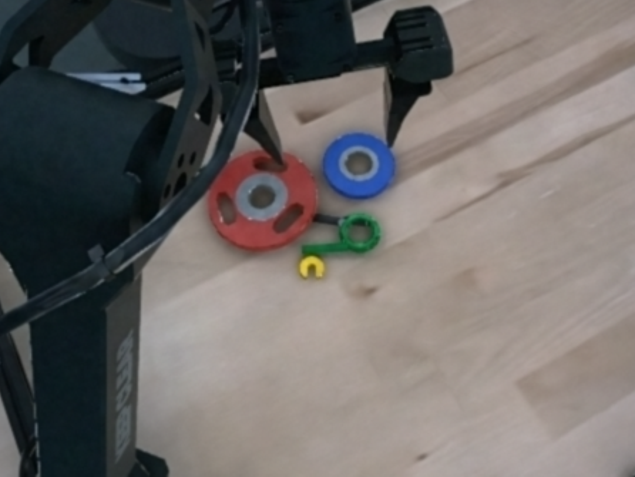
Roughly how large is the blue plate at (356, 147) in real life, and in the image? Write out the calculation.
True size ≈ 6.3 cm
Edge pixels: (323, 165), (395, 165)
Size in pixels = 395 − 323 = 72 px
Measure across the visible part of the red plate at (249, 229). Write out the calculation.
True size ≈ 9.6 cm
Edge pixels: (207, 200), (317, 200)
Size in pixels = 317 − 207 = 110 px
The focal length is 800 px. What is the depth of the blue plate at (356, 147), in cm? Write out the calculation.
Depth = focal length × true size ÷ size in pixels = 800 × 6.3 ÷ 72 = 70.0 cm
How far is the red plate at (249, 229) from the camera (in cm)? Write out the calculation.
Depth = focal length × true size ÷ size in pixels = 800 × 9.6 ÷ 110 = 69.8 cm
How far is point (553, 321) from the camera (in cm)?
64.1
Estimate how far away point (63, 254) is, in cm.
30.5
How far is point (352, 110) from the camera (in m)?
0.748
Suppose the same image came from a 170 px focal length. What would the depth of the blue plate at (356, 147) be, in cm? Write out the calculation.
Depth = focal length × true size ÷ size in pixels = 170 × 6.3 ÷ 72 = 14.9 cm
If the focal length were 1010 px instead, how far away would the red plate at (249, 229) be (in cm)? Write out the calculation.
Depth = focal length × true size ÷ size in pixels = 1010 × 9.6 ÷ 110 = 88.1 cm
